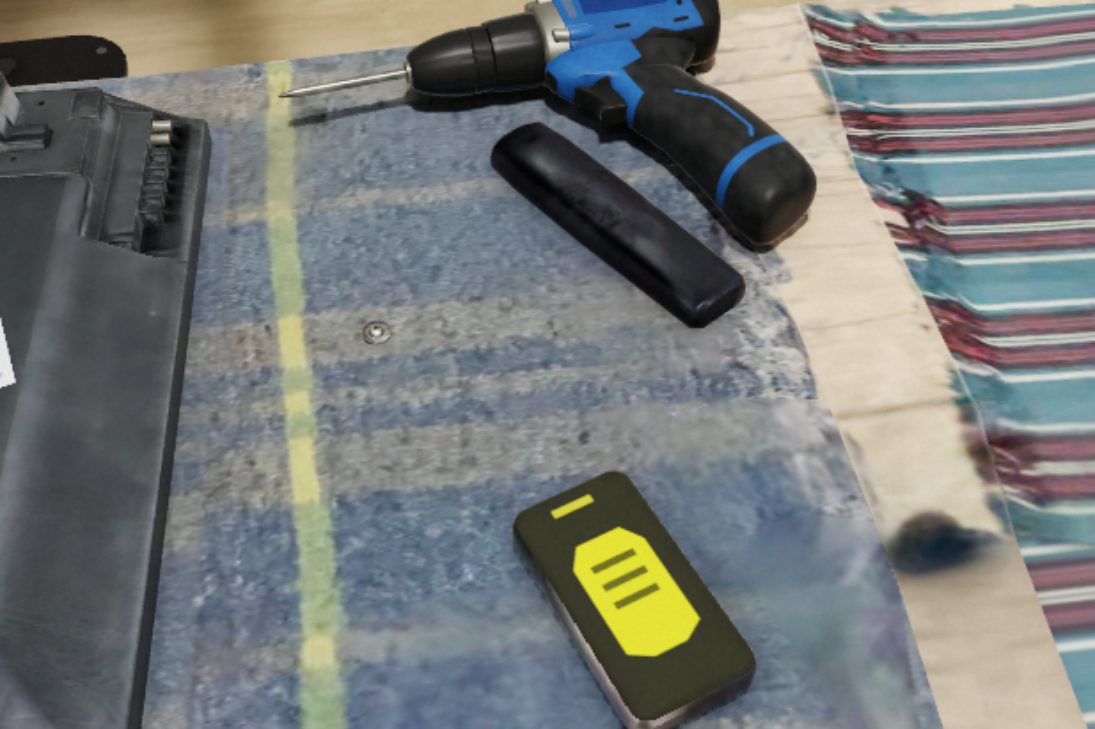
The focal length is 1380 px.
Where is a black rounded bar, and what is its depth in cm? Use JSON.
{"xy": [591, 217], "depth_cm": 76.6}
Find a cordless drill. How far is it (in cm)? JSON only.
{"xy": [755, 165], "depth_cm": 74.7}
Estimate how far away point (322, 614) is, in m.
0.63
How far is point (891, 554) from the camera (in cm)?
63.7
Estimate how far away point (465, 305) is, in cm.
75.1
